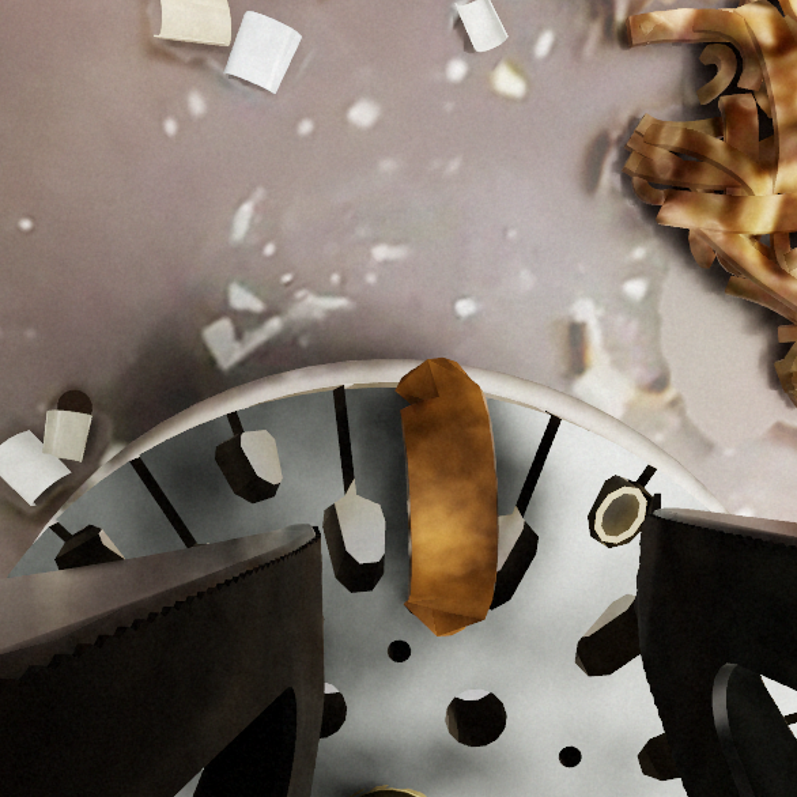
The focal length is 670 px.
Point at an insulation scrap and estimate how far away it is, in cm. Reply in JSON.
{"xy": [263, 51], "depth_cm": 17.0}
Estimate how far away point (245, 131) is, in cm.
17.6
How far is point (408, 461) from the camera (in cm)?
7.6
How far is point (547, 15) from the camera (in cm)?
17.3
